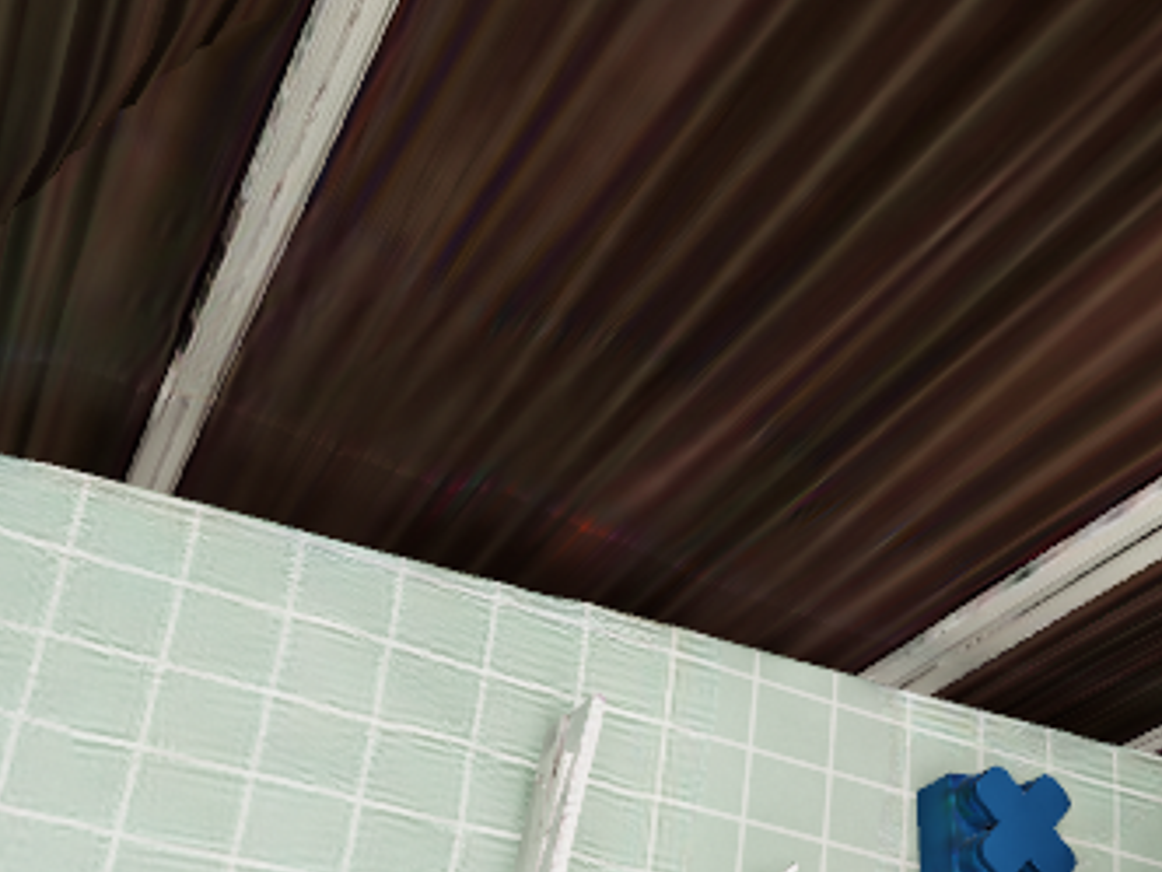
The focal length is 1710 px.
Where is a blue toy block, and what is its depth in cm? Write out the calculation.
Pixel: (960, 845)
Opposite edges: (917, 843), (1067, 843)
Size in the image = 1067 - 917 = 150 px
True size ≈ 7.9 cm
Distance from the camera = focal length × true size / size in the image = 1710 × 7.9 / 150 = 90.1 cm
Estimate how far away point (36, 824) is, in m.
0.687
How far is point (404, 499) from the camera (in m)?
1.202
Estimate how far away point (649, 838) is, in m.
0.828
